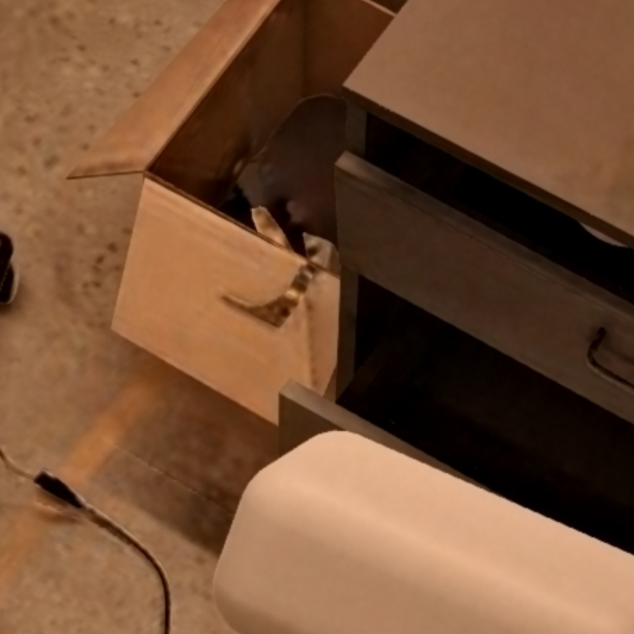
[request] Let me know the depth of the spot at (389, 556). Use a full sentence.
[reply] The distance between the lens and the spot at (389, 556) is 1.42 metres.
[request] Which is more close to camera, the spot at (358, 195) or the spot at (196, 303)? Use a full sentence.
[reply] For the spot at (358, 195) versus the spot at (196, 303), closer to the camera is the spot at (358, 195).
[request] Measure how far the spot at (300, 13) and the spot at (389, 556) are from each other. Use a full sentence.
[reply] From the spot at (300, 13) to the spot at (389, 556) it is 1.65 metres.
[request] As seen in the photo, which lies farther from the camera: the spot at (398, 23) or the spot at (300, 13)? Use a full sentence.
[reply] Ranking the spot at (398, 23) and the spot at (300, 13) by depth, the farther comes out as the spot at (300, 13).
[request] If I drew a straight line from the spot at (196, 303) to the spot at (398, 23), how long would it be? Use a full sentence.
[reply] In the real scene, the spot at (196, 303) and the spot at (398, 23) are separated by 0.63 metres, point to point.
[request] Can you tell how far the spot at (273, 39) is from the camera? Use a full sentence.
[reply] The spot at (273, 39) lies at roughly 2.97 metres from the camera.
